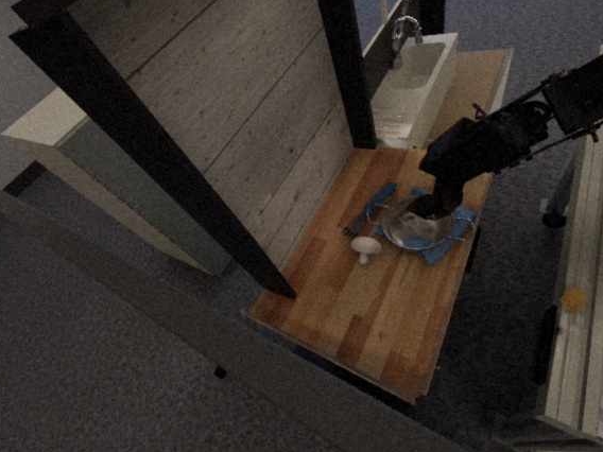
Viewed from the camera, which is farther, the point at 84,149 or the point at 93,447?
the point at 93,447

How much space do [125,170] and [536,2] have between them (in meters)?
2.121

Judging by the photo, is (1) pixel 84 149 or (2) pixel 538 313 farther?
(2) pixel 538 313

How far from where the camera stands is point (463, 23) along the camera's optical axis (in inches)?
67.39

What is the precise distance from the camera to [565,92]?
7.68 inches

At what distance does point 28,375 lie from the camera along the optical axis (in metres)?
1.270

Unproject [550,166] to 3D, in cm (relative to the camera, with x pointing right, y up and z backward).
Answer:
(85.1, 20.2, -104.1)

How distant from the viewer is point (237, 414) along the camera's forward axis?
0.899 meters

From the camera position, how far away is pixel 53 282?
159.1 centimetres

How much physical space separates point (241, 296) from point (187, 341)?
3.299 feet

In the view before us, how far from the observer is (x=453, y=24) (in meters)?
1.737

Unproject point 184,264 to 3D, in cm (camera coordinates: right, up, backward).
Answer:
(-53.3, -18.0, -134.5)

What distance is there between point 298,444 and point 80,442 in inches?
31.82

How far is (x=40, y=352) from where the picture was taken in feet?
4.337

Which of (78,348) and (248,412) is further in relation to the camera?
(78,348)

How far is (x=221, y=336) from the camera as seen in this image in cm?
16.8

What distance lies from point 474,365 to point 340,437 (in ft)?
2.749
